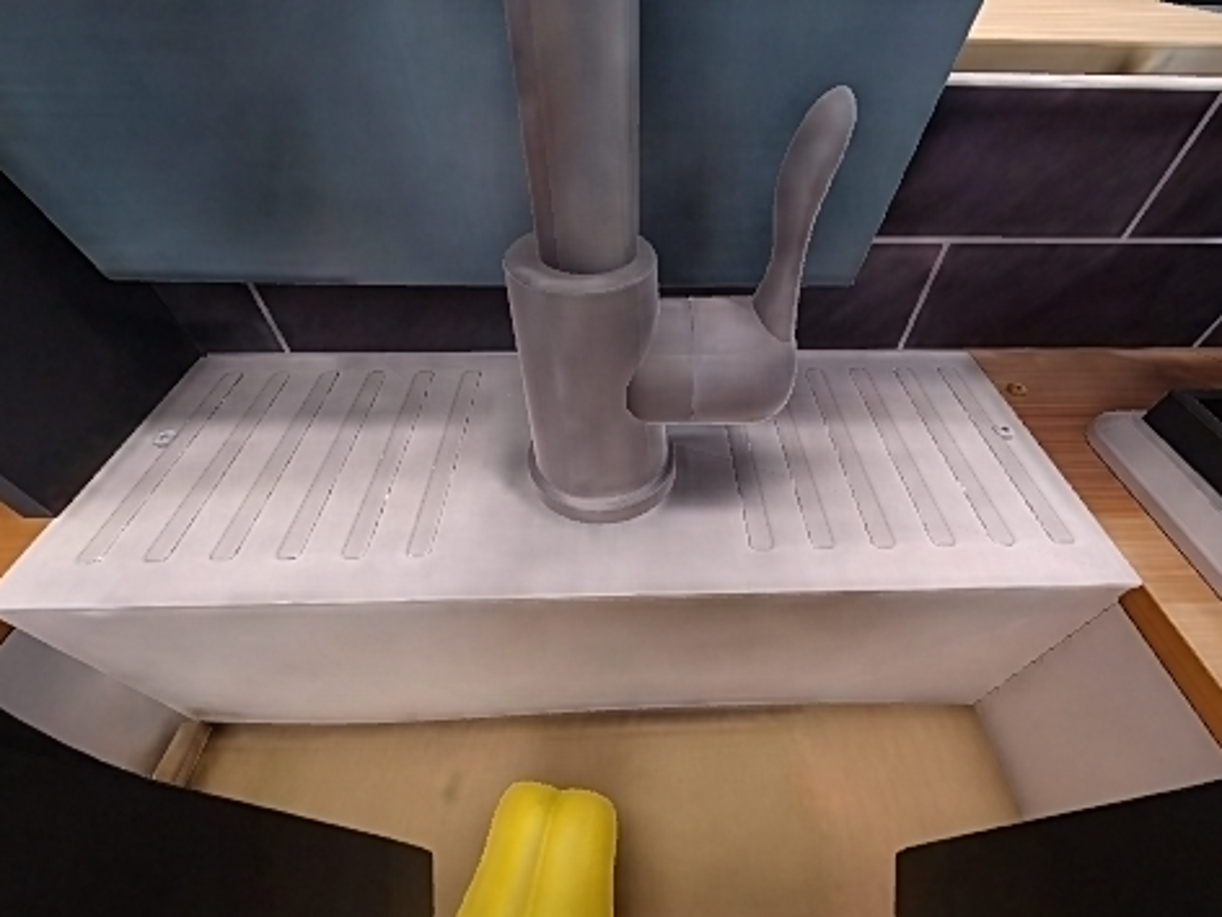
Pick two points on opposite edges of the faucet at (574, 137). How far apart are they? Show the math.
Real size ≈ 2.2 cm
Edge pixels: (523, 137), (636, 137)
Size in the image = 636 − 523 = 113 px
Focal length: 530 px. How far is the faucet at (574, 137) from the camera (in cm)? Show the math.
Depth = focal length × real size / size in the image = 530 × 2.2 / 113 = 10.3 cm
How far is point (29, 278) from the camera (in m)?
0.154
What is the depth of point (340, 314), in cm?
20.5
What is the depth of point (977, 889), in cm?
6.4
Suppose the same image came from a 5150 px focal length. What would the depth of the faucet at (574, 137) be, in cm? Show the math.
Depth = focal length × real size / size in the image = 5150 × 2.2 / 113 = 100.3 cm
